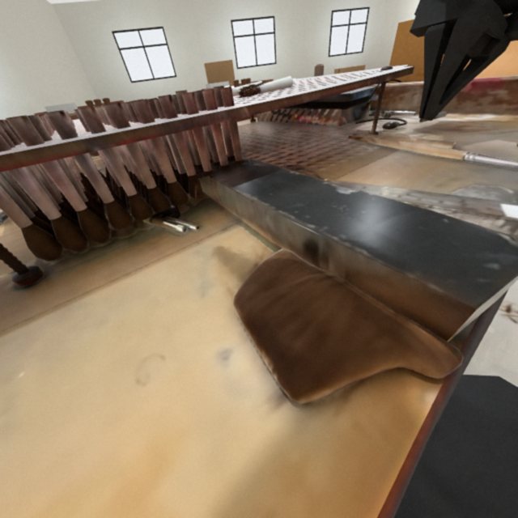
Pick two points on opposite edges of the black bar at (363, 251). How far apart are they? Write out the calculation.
True span ~ 13.0 cm
Opposite edges: (225, 208), (501, 295)
Span in pixels = sqrt((501 - 225)**2 + (295 - 208)**2) = 289 px
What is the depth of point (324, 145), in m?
0.258
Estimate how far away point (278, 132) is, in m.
0.345
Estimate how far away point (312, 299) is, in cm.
7.5
